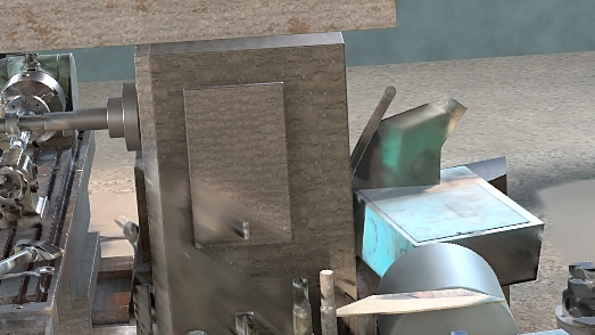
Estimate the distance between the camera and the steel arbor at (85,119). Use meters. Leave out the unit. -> 4.0
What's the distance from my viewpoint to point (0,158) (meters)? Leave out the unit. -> 3.9
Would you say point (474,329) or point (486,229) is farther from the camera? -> point (486,229)
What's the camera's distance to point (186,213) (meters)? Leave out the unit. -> 3.9
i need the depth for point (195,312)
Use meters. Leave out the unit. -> 3.9
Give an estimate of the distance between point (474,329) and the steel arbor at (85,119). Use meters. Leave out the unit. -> 1.0
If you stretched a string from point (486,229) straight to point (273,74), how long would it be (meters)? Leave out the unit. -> 2.0
